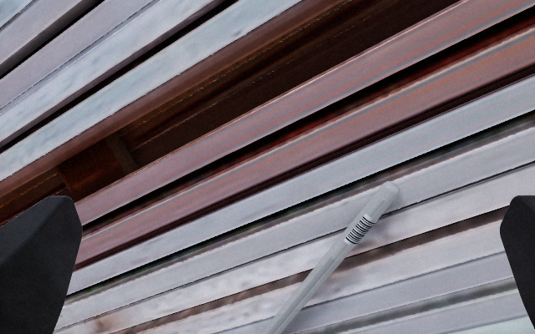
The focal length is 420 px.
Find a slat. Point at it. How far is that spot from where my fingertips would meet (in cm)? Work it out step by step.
Where the fingertips would meet: at (291, 215), depth ≈ 8.6 cm
Slat: at (330, 125), depth ≈ 20.6 cm
Ahead = object depth − fingertip depth = 20.6 − 8.6 = 12.0 cm
Right of the fingertips ≈ 2.6 cm
Down from the fingertips ≈ -3.0 cm
Straight-line distance = √(ahead² + right² + down²) = √(12.0² + 2.6² + (-3.0)²) = 12.6 cm
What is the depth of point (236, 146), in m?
0.224
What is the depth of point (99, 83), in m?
0.252
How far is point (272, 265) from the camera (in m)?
0.241
